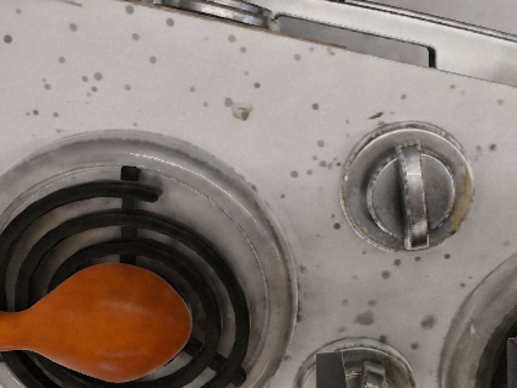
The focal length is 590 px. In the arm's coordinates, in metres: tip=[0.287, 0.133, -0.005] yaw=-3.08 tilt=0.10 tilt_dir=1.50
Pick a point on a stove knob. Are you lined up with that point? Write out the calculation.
Stove knob: pixel (412, 191)
Going straight down, the gripper lands at: (386, 265)
Offset right in the image ≈ 0.008 m
Offset up in the image ≈ 0.037 m
Image right, in the arm's axes = (cos(yaw), sin(yaw)) = (cos(-3.08), sin(-3.08)) = (-0.998, -0.062)
Image up, in the arm's axes = (-sin(yaw), cos(yaw)) = (0.062, -0.998)
Move = offset right × image right + offset up × image up = 0.008 × (-0.998, -0.062) + 0.037 × (0.062, -0.998) = (-0.006, -0.037) m
Target = tip + move = (0.287, 0.133) + (-0.006, -0.037) = (0.281, 0.096) m
Distance to move = √((-0.006)² + (-0.037)²) = 0.037 m
Lined up (within 0.02 m)? 0.037 ≥ 0.02, so no
